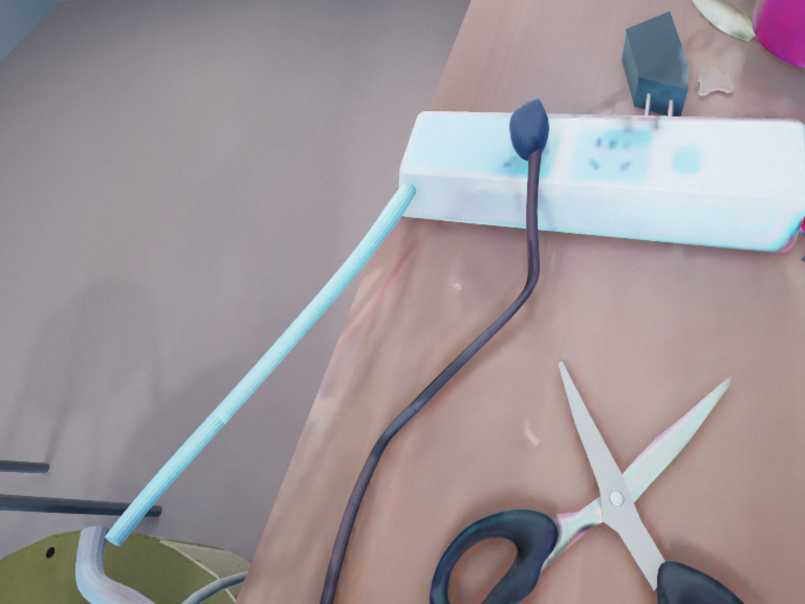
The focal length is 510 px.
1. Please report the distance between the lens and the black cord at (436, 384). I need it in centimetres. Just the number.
23.3
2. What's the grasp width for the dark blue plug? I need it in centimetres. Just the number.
1.9
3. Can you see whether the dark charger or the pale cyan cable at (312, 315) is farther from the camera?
dark charger
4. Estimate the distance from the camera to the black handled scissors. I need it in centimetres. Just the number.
19.1
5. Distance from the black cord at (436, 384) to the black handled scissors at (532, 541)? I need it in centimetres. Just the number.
7.5
